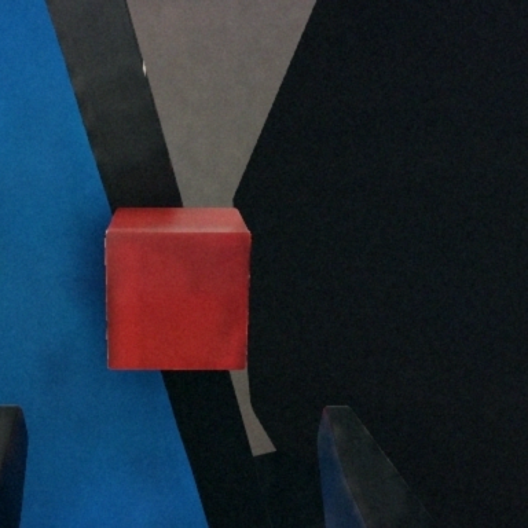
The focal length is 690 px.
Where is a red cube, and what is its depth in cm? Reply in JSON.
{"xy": [200, 312], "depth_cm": 14.2}
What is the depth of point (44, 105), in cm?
16.0
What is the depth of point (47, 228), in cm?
16.8
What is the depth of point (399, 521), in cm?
9.4
